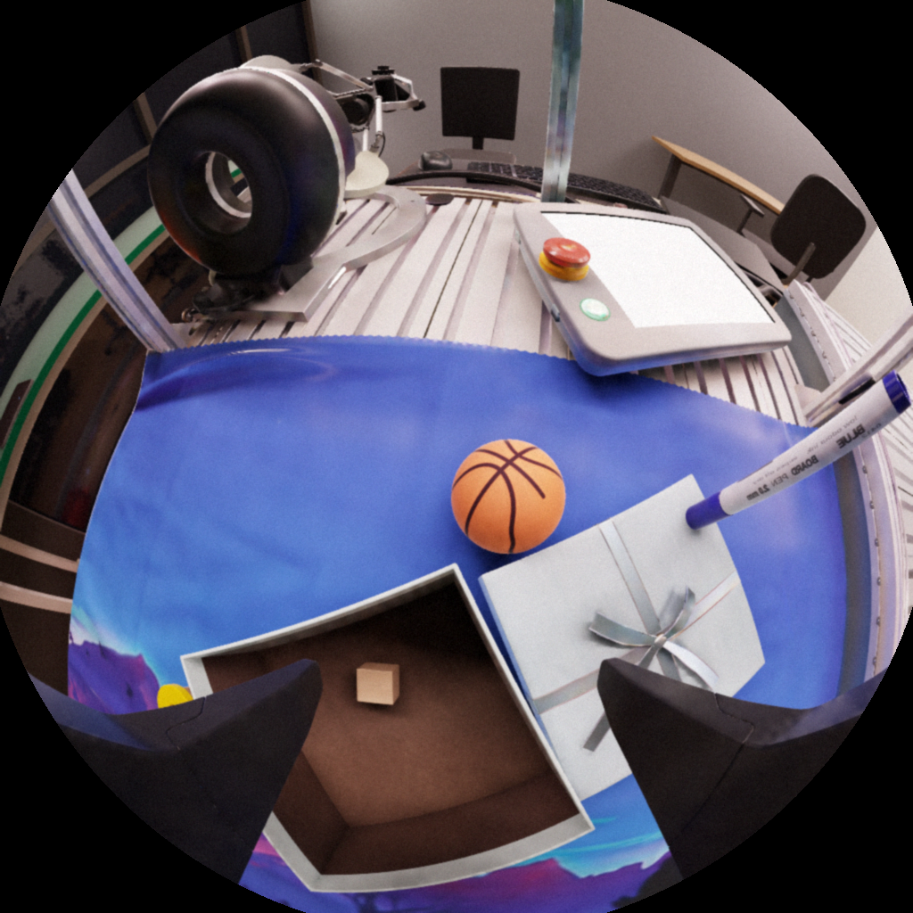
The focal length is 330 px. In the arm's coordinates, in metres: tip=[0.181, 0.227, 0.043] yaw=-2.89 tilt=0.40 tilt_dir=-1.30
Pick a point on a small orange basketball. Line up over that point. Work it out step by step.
Small orange basketball: at (524, 511)
Where the gripper would land: (459, 640)
Error right in the picture ≈ 0.029 m
Error up in the picture ≈ 0.063 m
Picture right, in the arm's axes = (cos(yaw), sin(yaw)) = (cos(-2.89), sin(-2.89)) = (-0.969, -0.249)
Picture up, in the arm's axes = (-sin(yaw), cos(yaw)) = (0.249, -0.969)
Move = error right × picture right + error up × picture up = 0.029 × (-0.969, -0.249) + 0.063 × (0.249, -0.969) = (-0.012, -0.068) m
Goal = tip + move = (0.181, 0.227) + (-0.012, -0.068) = (0.169, 0.159) m
Distance to move = √((-0.012)² + (-0.068)²) = 0.069 m
Already lined up (within 0.02 m)? 0.069 ≥ 0.02, so no
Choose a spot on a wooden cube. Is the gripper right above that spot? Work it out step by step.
Wooden cube: at (386, 681)
Where the gripper would land: (459, 640)
Error right in the picture ≈ -0.037 m
Error up in the picture ≈ -0.021 m
Picture right, in the arm's axes = (cos(yaw), sin(yaw)) = (cos(-2.89), sin(-2.89)) = (-0.969, -0.249)
Picture up, in the arm's axes = (-sin(yaw), cos(yaw)) = (0.249, -0.969)
Move = error right × picture right + error up × picture up = -0.037 × (-0.969, -0.249) + (-0.021) × (0.249, -0.969) = (0.031, 0.030) m
Goal = tip + move = (0.181, 0.227) + (0.031, 0.030) = (0.212, 0.257) m
Distance to move = √(0.031² + 0.030²) = 0.043 m
Lined up (within 0.02 m)? 0.043 ≥ 0.02, so no
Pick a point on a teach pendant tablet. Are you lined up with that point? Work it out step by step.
Teach pendant tablet: at (610, 262)
Where the gripper would land: (459, 640)
Error right in the picture ≈ 0.142 m
Error up in the picture ≈ 0.294 m
Picture right, in the arm's axes = (cos(yaw), sin(yaw)) = (cos(-2.89), sin(-2.89)) = (-0.969, -0.249)
Picture up, in the arm's axes = (-sin(yaw), cos(yaw)) = (0.249, -0.969)
Move = error right × picture right + error up × picture up = 0.142 × (-0.969, -0.249) + 0.294 × (0.249, -0.969) = (-0.064, -0.320) m
Goal = tip + move = (0.181, 0.227) + (-0.064, -0.320) = (0.117, -0.093) m
Distance to move = √((-0.064)² + (-0.320)²) = 0.326 m
Lined up (within 0.02 m)? 0.326 ≥ 0.02, so no
